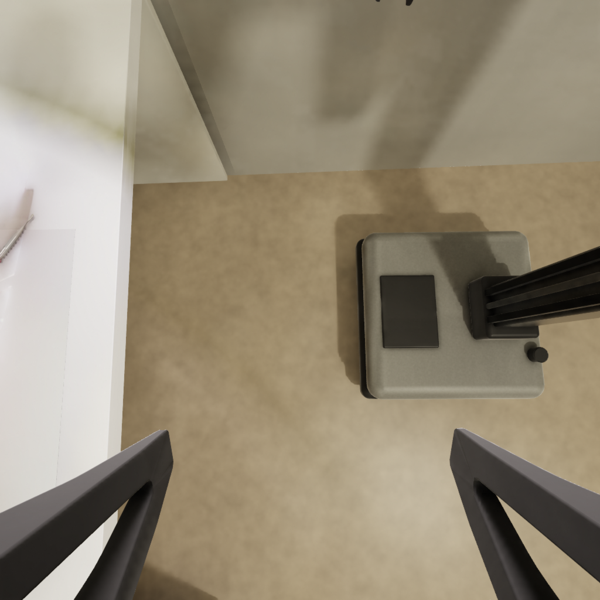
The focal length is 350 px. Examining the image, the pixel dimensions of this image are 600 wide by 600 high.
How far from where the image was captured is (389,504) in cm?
105.6

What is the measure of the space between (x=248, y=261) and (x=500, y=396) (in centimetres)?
85.1

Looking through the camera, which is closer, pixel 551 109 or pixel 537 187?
pixel 551 109

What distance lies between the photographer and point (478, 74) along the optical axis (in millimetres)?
820

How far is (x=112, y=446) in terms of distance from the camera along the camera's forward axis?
1.304ft

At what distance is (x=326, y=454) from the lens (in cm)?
108.2

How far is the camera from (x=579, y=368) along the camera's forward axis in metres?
1.111

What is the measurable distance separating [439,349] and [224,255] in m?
0.743

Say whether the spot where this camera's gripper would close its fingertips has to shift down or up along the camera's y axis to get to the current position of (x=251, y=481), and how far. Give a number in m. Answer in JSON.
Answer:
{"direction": "down", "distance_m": 0.518}

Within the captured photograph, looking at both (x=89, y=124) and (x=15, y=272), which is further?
(x=89, y=124)

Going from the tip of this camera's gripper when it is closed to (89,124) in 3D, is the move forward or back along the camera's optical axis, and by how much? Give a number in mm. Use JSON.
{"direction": "forward", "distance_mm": 342}

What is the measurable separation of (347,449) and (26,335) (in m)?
0.928

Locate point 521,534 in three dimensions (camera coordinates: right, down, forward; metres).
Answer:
(0.664, 0.702, 1.037)

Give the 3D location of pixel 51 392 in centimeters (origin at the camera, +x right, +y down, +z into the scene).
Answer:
(-28.6, 10.7, 39.8)

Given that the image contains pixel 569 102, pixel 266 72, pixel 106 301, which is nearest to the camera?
pixel 106 301

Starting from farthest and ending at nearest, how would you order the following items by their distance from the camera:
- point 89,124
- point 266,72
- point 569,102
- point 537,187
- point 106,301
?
point 537,187 → point 569,102 → point 266,72 → point 89,124 → point 106,301

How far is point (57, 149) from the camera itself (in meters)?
0.447

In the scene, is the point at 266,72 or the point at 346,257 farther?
the point at 346,257

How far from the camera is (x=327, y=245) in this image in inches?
46.81

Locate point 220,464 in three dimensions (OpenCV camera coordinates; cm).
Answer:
(-25.0, 51.6, 108.2)

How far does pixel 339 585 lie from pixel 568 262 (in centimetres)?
106.3

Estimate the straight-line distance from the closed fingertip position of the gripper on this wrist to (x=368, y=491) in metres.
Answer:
1.116

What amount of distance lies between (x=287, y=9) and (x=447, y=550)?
1429 millimetres

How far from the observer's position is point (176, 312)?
116.1 centimetres

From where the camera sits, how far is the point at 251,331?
114.6 cm

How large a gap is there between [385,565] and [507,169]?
4.439ft

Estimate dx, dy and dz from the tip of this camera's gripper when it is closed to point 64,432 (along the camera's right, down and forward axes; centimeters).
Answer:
(-27.0, 10.4, 28.1)
